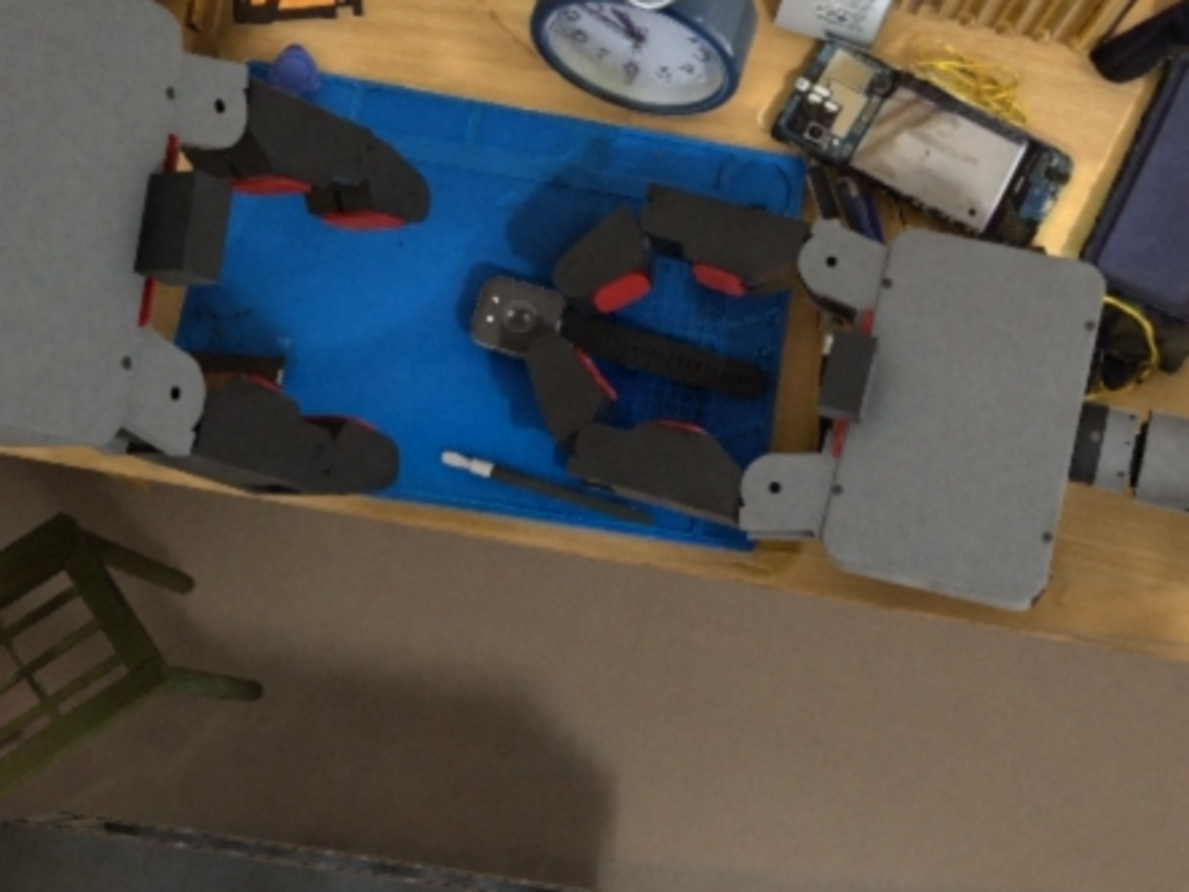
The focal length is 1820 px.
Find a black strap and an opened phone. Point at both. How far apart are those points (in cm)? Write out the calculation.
Black strap: pixel (571, 325), depth ≈ 97.7 cm
Opened phone: pixel (874, 148), depth ≈ 104.4 cm
Gap in the image plane ≈ 19.1 cm
Depth gap = 104.4 - 97.7 = 6.7 cm
Total distance = √(gap in the image plane² + depth gap²) = √(19.1² + 6.7²) = 20.2 cm
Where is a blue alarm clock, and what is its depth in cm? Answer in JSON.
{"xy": [676, 4], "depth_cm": 92.7}
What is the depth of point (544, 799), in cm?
163.8
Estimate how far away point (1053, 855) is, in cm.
169.3
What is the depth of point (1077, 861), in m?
1.70
